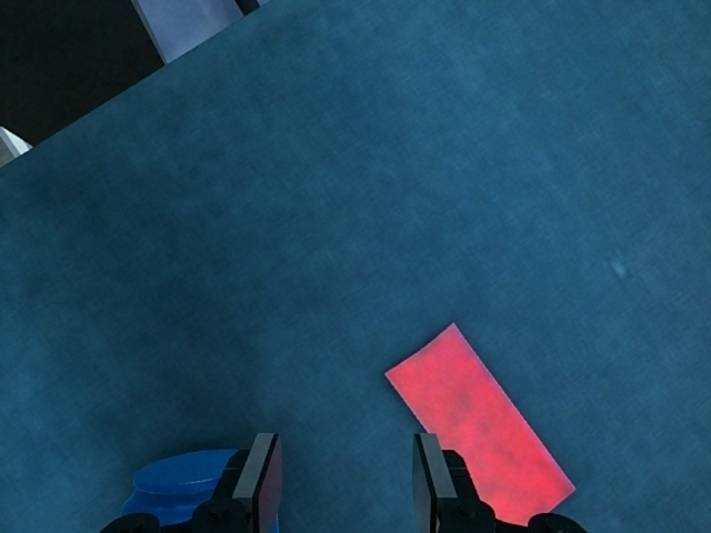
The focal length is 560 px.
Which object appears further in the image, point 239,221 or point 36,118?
point 36,118

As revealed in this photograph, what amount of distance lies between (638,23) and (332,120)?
0.19m

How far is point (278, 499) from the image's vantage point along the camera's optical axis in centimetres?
17.0

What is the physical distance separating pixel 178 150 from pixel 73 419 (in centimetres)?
14.5

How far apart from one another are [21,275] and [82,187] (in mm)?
53

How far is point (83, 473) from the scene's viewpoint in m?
0.27

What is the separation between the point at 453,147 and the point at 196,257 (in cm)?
15.1

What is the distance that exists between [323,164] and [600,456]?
217mm

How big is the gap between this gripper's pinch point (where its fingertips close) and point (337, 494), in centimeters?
12.7

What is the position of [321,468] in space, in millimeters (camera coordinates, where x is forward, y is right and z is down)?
(286, -17, 103)

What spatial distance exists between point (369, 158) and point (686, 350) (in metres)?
0.21

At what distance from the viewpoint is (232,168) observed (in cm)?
29.5

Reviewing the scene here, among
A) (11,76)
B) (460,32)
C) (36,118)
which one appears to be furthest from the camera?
(36,118)

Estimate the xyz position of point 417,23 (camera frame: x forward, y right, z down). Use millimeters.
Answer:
(313, 35, -136)

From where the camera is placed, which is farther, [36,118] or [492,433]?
[36,118]

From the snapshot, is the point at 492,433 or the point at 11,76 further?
the point at 11,76

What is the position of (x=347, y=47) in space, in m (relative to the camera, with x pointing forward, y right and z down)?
(0.307, -0.005, -0.121)

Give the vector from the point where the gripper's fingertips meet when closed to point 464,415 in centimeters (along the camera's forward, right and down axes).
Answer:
(12.2, 6.0, 1.6)

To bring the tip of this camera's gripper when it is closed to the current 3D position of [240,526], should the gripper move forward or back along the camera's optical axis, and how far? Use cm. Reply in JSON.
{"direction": "back", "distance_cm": 4.6}

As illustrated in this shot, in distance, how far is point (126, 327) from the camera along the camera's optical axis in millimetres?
282

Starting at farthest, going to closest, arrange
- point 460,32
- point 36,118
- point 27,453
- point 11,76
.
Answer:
1. point 36,118
2. point 11,76
3. point 460,32
4. point 27,453

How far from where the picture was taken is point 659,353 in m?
0.31

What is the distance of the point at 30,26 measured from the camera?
14.14 inches

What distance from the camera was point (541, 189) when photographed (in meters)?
0.31

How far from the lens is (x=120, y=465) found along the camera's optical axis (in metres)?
0.28

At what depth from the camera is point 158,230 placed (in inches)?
11.34

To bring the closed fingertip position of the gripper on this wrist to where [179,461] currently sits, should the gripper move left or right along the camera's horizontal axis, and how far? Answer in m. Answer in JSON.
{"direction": "left", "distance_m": 0.079}
